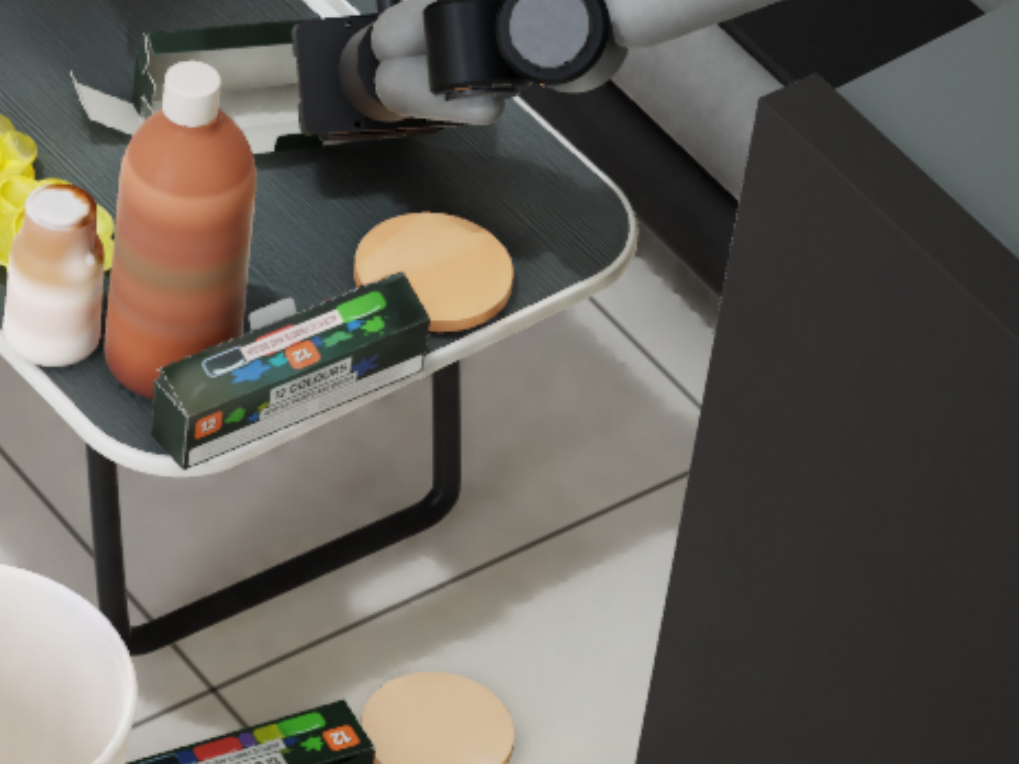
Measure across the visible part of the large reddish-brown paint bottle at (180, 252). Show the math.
Physical size ≈ 7.3 cm
Endpoints: (114, 247), (248, 259)
Apparent size = √((248 - 114)² + (259 - 247)²) = 135 px
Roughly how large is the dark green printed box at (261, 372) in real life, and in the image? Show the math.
Physical size ≈ 16.8 cm
Endpoints: (151, 419), (423, 305)
Apparent size = √((423 - 151)² + (419 - 305)²) = 295 px
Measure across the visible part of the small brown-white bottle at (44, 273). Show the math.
Physical size ≈ 5.2 cm
Endpoints: (9, 271), (102, 277)
Apparent size = √((102 - 9)² + (277 - 271)²) = 93 px
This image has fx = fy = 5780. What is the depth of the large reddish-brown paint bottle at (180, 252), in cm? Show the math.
Distance from the camera = focal length · physical size / apparent size = 5780 · 7.3 / 135 = 312.5 cm
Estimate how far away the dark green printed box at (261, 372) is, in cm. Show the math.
Distance from the camera = focal length · physical size / apparent size = 5780 · 16.8 / 295 = 329.2 cm
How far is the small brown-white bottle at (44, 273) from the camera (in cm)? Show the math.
Distance from the camera = focal length · physical size / apparent size = 5780 · 5.2 / 93 = 323.2 cm
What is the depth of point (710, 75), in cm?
353.3
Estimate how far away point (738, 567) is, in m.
3.074
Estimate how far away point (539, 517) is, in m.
3.512
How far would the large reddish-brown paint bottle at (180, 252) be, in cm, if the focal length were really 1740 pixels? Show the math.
Distance from the camera = focal length · physical size / apparent size = 1740 · 7.3 / 135 = 94.1 cm
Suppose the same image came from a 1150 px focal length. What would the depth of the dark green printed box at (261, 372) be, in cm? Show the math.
Distance from the camera = focal length · physical size / apparent size = 1150 · 16.8 / 295 = 65.5 cm
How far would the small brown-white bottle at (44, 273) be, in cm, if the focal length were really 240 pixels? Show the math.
Distance from the camera = focal length · physical size / apparent size = 240 · 5.2 / 93 = 13.4 cm
